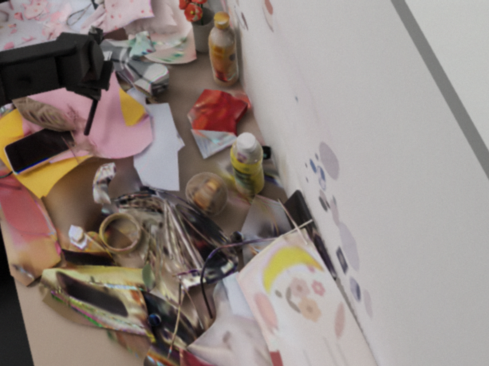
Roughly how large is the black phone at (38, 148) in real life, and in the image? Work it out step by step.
Physical span ≈ 15.0 cm
Edges: (8, 162), (72, 133)
Apparent span = √((72 − 8)² + (162 − 133)²) = 70 px
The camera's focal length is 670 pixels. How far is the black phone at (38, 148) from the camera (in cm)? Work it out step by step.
Depth = focal length × physical span ÷ apparent span = 670 × 15.0 ÷ 70 = 143.6 cm
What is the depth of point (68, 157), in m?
1.462
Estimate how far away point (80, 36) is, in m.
1.291
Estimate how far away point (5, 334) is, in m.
2.132
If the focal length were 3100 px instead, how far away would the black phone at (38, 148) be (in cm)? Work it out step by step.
Depth = focal length × physical span ÷ apparent span = 3100 × 15.0 ÷ 70 = 664.3 cm
